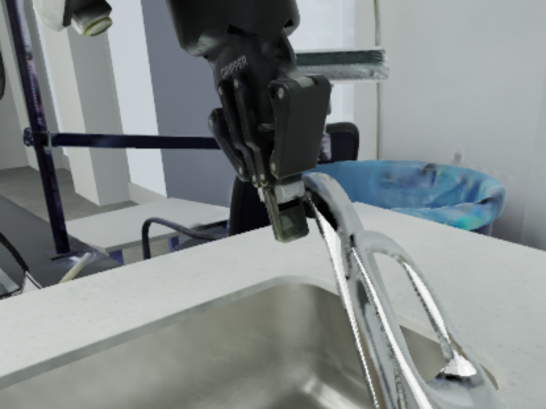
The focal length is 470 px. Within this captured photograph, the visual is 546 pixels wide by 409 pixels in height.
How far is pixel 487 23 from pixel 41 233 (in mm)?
1203

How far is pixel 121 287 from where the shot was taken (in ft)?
1.679

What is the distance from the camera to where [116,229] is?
6.613ft

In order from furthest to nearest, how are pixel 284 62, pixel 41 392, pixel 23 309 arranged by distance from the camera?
pixel 23 309, pixel 41 392, pixel 284 62

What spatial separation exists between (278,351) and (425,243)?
0.762 feet

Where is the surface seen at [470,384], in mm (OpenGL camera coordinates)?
(76, -69, -168)

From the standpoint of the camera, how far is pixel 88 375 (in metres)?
0.418

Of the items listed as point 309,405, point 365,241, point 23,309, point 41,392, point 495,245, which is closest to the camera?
point 365,241

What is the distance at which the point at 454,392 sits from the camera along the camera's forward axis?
0.544 ft

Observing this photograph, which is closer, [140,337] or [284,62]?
[284,62]

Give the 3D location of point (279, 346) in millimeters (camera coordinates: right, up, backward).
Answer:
(9, -172, -551)

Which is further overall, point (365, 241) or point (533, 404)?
point (533, 404)

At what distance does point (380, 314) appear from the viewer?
178 millimetres

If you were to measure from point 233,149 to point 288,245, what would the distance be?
0.300 meters

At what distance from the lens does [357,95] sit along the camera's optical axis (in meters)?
1.552

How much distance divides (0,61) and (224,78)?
0.488 meters

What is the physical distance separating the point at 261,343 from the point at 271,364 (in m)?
0.038

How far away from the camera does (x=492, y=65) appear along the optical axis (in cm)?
116.3

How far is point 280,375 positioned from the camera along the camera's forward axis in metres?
0.554

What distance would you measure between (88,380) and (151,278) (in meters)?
0.137

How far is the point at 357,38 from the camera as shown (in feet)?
4.949

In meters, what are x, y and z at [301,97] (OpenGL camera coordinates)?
(0.015, 0.053, -0.242)

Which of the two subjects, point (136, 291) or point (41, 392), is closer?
point (41, 392)
